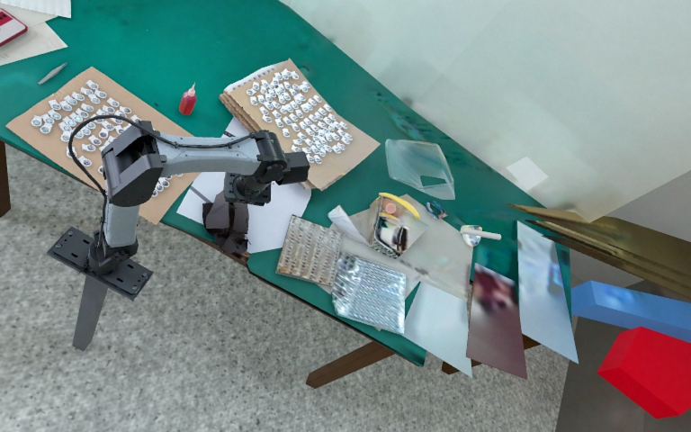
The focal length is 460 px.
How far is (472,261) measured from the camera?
170.6 centimetres

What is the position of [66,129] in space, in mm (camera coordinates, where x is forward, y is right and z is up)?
(1156, -702, 218)

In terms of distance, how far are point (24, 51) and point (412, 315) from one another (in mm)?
1305

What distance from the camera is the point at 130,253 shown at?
987mm

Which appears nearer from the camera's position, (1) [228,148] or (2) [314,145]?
(1) [228,148]

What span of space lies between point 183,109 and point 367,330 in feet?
2.761

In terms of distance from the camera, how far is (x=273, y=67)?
1522 mm

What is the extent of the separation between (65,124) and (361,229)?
0.876 meters

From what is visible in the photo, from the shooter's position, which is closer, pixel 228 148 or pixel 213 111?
pixel 228 148

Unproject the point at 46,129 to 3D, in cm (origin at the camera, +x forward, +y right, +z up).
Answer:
(112.9, -73.4, 21.3)

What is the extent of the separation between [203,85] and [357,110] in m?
0.597

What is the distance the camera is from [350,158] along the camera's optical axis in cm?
146.6

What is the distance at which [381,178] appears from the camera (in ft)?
5.494

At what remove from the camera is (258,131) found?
888 millimetres

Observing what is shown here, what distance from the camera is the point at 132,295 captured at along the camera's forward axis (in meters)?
1.054

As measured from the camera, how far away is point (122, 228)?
89.6 cm

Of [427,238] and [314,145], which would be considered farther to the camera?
[427,238]
